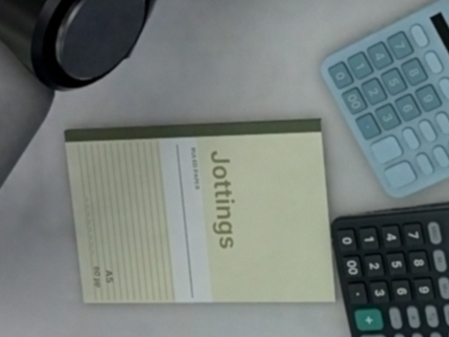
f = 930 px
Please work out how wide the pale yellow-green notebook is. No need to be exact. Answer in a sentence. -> Side to side, the width of the pale yellow-green notebook is about 6 inches.
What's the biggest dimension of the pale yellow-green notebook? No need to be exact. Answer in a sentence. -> Based on the photo, the length of the pale yellow-green notebook is estimated at 8 inches.
